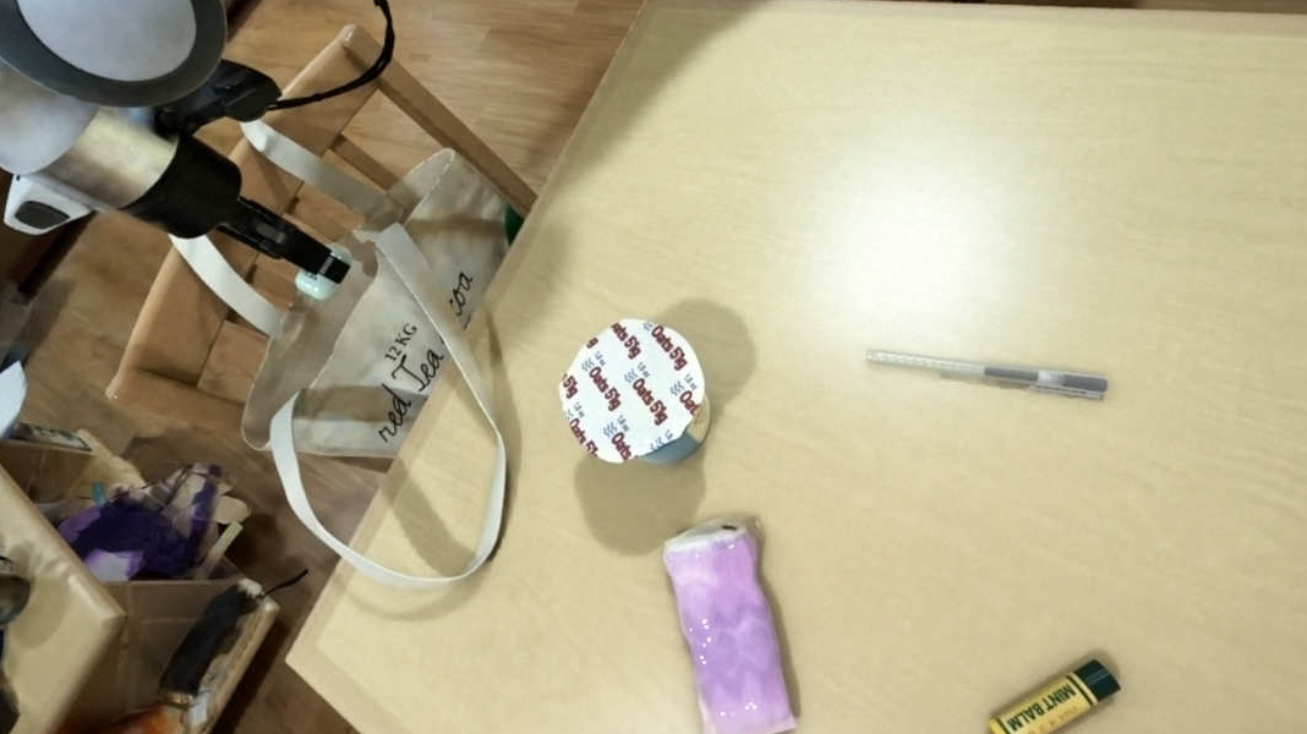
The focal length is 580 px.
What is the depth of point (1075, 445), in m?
0.360
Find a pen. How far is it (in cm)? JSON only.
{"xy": [1061, 378], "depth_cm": 36.6}
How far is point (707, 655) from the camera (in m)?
0.366
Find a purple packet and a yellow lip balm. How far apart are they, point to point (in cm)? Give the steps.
Purple packet: pixel (734, 634), depth ≈ 36.3 cm
Yellow lip balm: pixel (1044, 702), depth ≈ 30.8 cm
Gap in the image plane ≈ 15.6 cm
Depth gap = 36.3 - 30.8 = 5.5 cm
Distance = sqrt(gap in the image plane^2 + depth gap^2) = sqrt(15.6^2 + 5.5^2) = 16.5 cm
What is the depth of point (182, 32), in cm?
29.7
